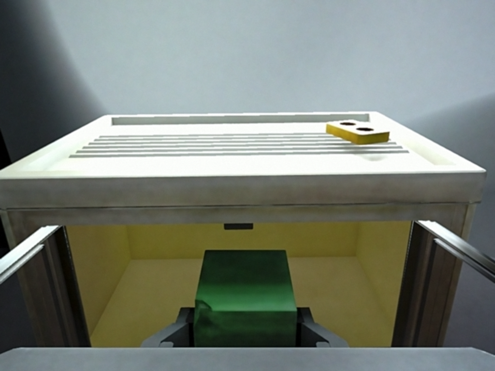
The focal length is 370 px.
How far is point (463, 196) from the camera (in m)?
0.20
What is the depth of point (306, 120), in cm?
35.8
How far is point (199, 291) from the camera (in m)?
0.18
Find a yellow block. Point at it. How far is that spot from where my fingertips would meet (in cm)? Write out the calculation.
Where the fingertips would meet: at (245, 317), depth ≈ 19.8 cm
Yellow block: at (364, 130), depth ≈ 26.6 cm
Ahead = object depth - fingertip depth = 26.6 - 19.8 = 6.8 cm
Right of the fingertips ≈ 8.5 cm
Down from the fingertips ≈ -11.1 cm
Straight-line distance = √(ahead² + right² + down²) = √(6.8² + 8.5² + (-11.1)²) = 15.5 cm
